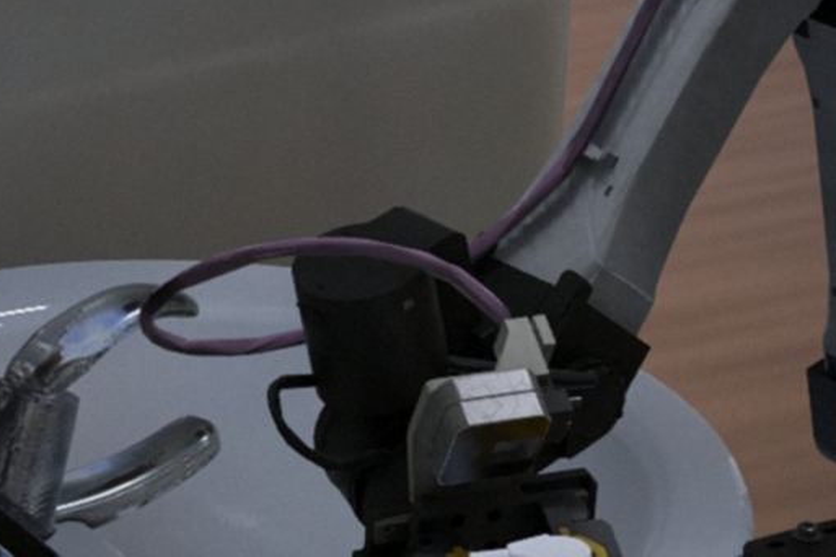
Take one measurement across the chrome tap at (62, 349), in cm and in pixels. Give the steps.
Real size ~ 8.8 cm
Edge pixels: (19, 387), (140, 283)
Apparent size = sqrt((140 - 19)**2 + (387 - 283)**2) = 160 px
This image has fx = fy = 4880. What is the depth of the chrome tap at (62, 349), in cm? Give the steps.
Depth = focal length * real size / apparent size = 4880 * 8.8 / 160 = 268.4 cm
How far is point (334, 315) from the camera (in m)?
1.97
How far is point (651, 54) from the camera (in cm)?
206.7
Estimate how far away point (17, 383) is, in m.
2.52
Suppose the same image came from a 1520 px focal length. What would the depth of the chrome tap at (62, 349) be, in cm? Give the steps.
Depth = focal length * real size / apparent size = 1520 * 8.8 / 160 = 83.6 cm
